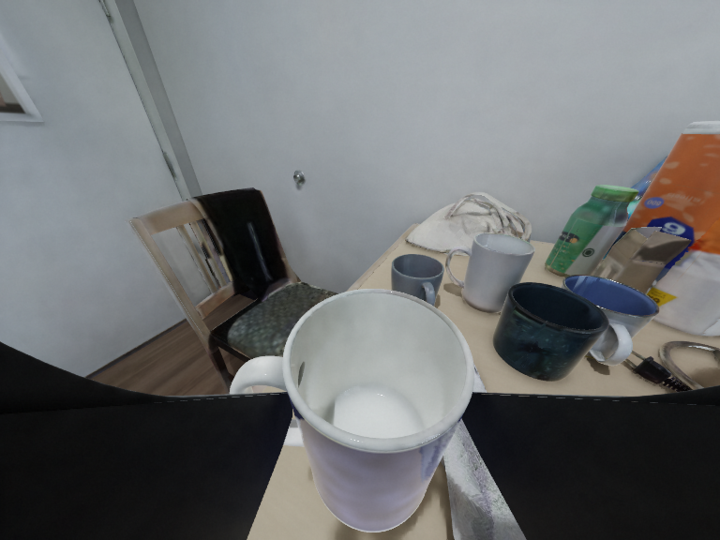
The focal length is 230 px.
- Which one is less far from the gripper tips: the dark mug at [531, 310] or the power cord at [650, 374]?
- The dark mug.
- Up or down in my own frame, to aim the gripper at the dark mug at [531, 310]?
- Down.
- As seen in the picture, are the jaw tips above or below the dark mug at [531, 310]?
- Below.
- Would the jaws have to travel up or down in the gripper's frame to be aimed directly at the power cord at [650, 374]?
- Down.
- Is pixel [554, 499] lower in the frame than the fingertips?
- Yes.
